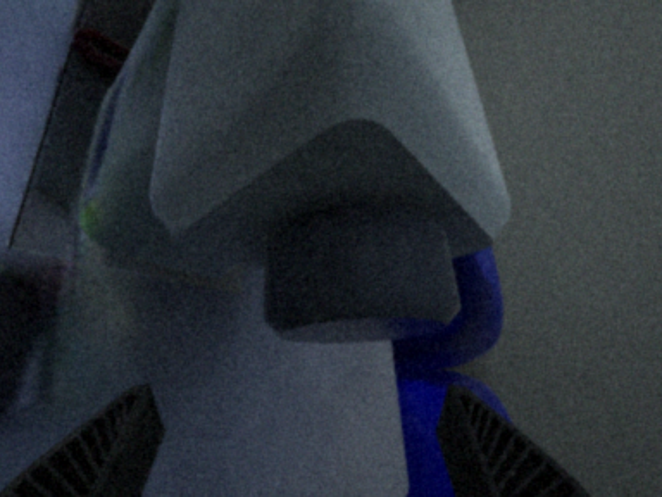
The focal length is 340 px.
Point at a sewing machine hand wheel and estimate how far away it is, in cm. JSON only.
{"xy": [395, 259], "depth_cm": 10.6}
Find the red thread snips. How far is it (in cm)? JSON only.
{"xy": [90, 40], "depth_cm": 26.5}
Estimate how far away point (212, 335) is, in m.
0.294
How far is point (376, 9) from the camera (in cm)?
7.6
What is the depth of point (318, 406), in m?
0.370
